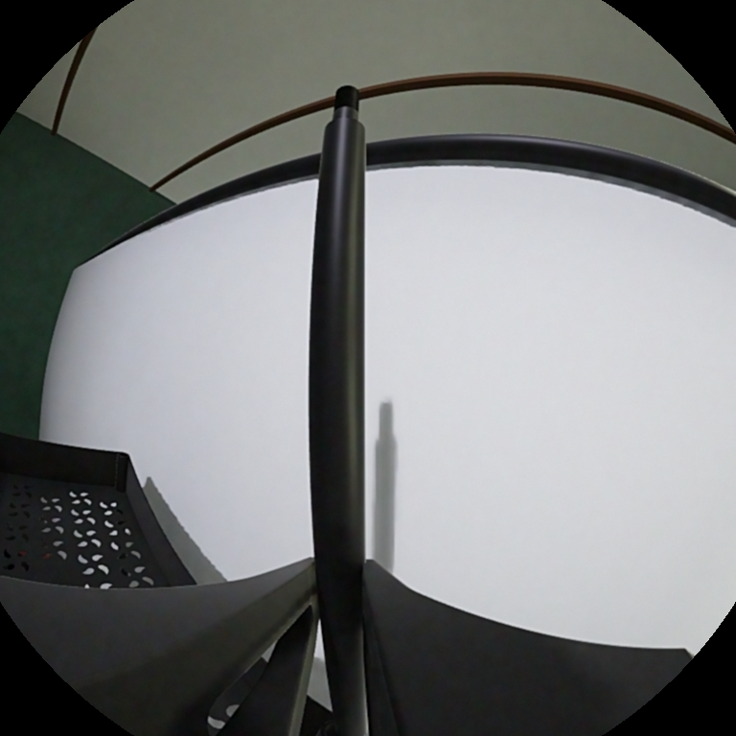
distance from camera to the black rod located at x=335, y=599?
56 millimeters
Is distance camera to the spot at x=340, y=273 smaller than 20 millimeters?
no
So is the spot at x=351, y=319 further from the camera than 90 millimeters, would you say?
no
